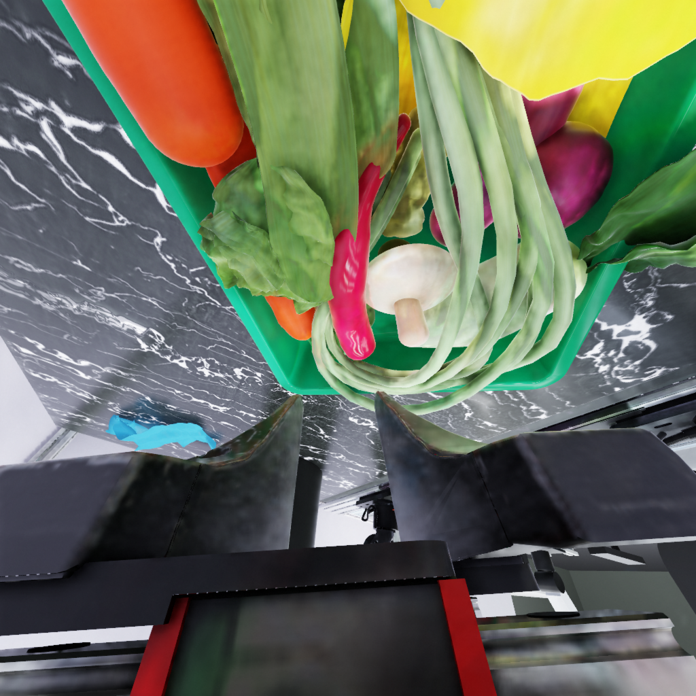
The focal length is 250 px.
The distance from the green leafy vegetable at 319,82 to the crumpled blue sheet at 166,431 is 60.7cm.
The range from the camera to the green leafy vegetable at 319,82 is 9.5cm.
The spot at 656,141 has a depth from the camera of 10.4cm.
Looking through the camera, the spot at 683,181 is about 10.0cm away.
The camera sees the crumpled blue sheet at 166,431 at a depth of 50.6cm.
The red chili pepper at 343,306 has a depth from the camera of 16.4cm.
